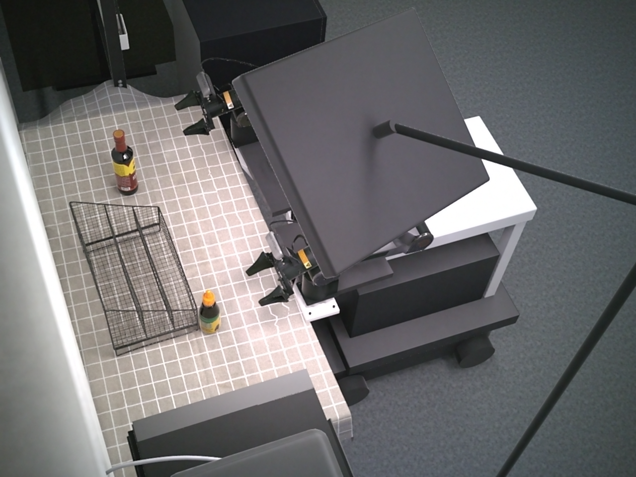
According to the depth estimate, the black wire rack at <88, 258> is 7 feet from the camera.
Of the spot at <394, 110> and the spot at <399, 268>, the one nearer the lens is the spot at <394, 110>.
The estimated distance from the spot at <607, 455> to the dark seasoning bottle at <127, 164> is 6 feet.
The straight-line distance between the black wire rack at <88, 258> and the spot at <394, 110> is 3 feet.
